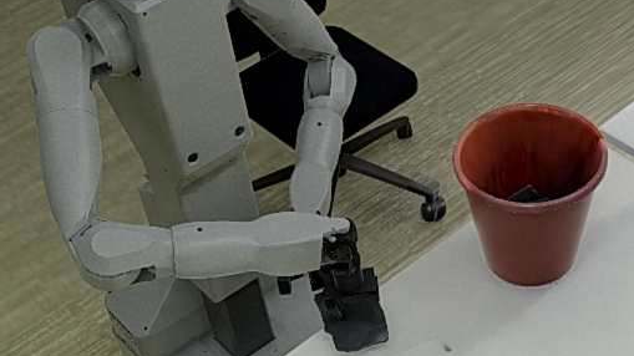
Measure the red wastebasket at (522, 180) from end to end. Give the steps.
Real span ≈ 36.4 cm
Edge pixels: (492, 271), (548, 104)
Span in the image = √((548 − 492)² + (271 − 104)²) = 176 px
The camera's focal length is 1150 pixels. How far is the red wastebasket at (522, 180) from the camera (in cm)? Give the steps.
Depth = focal length × real span / span in the image = 1150 × 36.4 / 176 = 237.8 cm
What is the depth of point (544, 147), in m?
2.424
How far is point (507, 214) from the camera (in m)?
2.224
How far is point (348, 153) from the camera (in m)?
3.684
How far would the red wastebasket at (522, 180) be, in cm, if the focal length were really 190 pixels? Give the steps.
Depth = focal length × real span / span in the image = 190 × 36.4 / 176 = 39.3 cm
